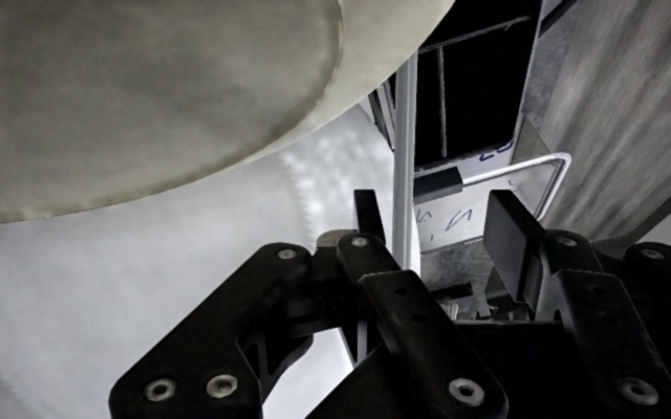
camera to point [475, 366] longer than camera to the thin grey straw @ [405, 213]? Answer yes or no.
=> no
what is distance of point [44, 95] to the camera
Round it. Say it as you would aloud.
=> nine centimetres
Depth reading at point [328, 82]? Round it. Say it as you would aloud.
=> eleven centimetres
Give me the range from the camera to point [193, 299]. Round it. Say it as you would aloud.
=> twenty centimetres
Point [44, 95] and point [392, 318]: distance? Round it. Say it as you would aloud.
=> seven centimetres
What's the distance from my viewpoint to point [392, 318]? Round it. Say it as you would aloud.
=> nine centimetres
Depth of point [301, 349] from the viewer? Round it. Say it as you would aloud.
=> twelve centimetres
